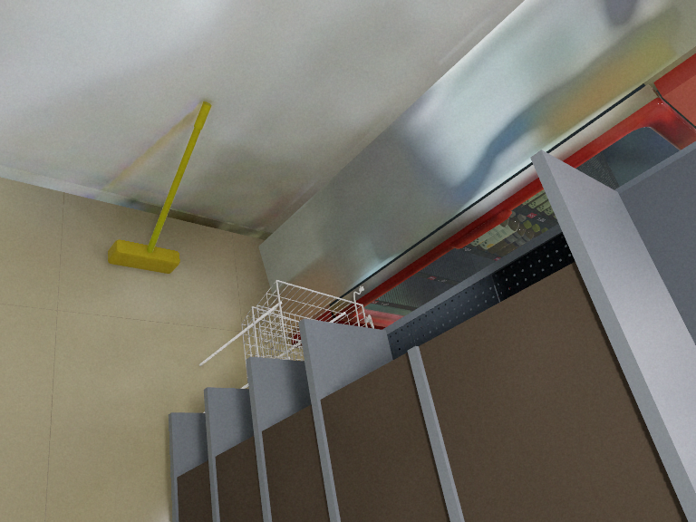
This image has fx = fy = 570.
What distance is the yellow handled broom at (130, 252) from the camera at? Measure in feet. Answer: 7.7
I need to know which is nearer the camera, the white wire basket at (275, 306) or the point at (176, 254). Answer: white wire basket at (275, 306)
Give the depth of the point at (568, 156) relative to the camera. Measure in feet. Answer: 6.0
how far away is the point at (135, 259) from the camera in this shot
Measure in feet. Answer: 7.8
